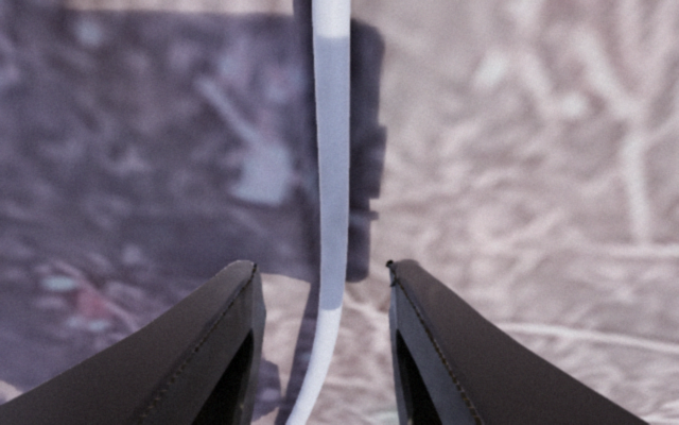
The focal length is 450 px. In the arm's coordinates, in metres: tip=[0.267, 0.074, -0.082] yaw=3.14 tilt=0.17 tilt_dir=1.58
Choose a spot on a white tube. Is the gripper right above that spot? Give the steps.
White tube: at (329, 153)
Going straight down, the gripper lands at: (327, 239)
Offset right in the image ≈ 0.000 m
Offset up in the image ≈ 0.023 m
Image right, in the arm's axes = (cos(yaw), sin(yaw)) = (cos(3.14), sin(3.14)) = (-1.000, 0.002)
Image up, in the arm's axes = (-sin(yaw), cos(yaw)) = (-0.002, -1.000)
Move = offset right · image right + offset up · image up = 0.000 · (-1.000, 0.002) + 0.023 · (-0.002, -1.000) = (0.000, -0.023) m
Target = tip + move = (0.267, 0.074) + (0.000, -0.023) = (0.267, 0.051) m
Length of the move = √(0.000² + (-0.023)²) = 0.023 m
Lined up (within 0.02 m)? 0.023 ≥ 0.02, so no
